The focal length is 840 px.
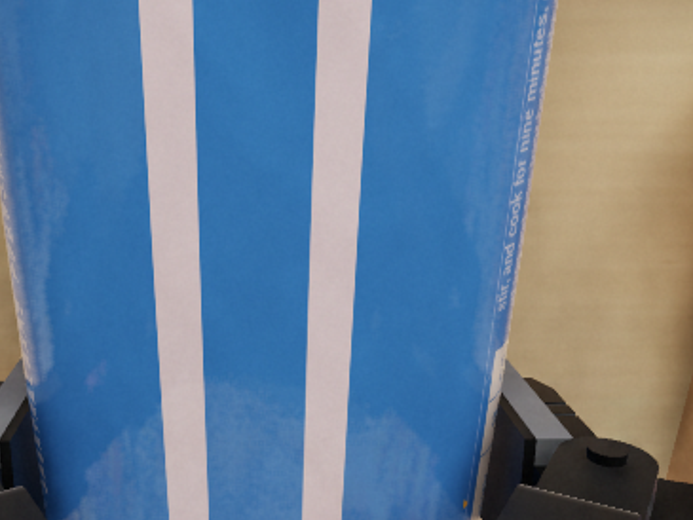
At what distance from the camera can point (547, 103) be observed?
0.569ft

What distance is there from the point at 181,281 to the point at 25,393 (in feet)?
0.13

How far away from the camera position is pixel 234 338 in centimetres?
10.7

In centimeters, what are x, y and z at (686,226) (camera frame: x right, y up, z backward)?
(7.1, 0.7, -18.8)

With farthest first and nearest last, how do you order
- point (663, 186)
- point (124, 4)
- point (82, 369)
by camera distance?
point (663, 186)
point (82, 369)
point (124, 4)

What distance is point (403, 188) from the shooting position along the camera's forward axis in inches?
4.02

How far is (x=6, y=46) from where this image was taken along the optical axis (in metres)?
0.09

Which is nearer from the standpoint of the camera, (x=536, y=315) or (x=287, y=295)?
(x=287, y=295)

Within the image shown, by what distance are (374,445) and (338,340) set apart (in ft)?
0.06

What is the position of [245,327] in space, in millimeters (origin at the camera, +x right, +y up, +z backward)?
(-13, -9, -107)

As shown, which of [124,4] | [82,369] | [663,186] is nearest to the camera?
[124,4]

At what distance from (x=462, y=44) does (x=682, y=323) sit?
124mm

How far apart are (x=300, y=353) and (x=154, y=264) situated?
0.02m

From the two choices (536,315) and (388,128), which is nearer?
(388,128)

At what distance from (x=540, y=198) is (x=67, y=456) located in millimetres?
111

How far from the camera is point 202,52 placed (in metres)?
0.09

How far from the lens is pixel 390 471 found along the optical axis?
12.1 centimetres

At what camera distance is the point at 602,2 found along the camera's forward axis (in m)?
0.17

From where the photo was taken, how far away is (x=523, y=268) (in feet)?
0.62

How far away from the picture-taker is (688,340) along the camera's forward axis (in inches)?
7.86

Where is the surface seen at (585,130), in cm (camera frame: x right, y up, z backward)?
(4.7, 2.6, -17.7)
